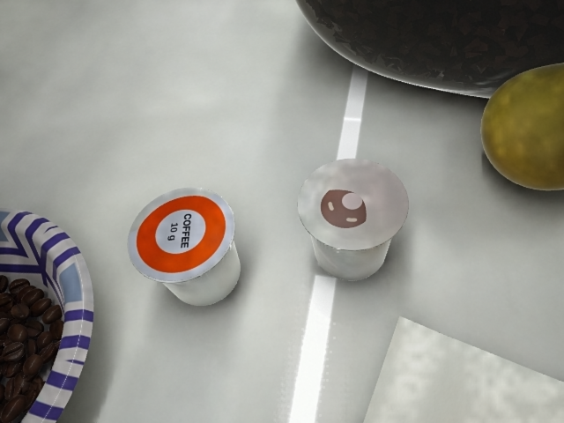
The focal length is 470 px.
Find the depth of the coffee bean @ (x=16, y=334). 23.1cm.
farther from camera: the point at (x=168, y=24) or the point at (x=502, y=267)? The point at (x=168, y=24) lies farther out.
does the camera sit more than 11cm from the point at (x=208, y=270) yes
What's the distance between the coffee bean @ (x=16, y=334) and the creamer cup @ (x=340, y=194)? It comes to 17.3cm.
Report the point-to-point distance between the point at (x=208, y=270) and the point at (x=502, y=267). Looks like 14.7cm.
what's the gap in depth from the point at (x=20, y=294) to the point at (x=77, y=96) 9.5cm farther.
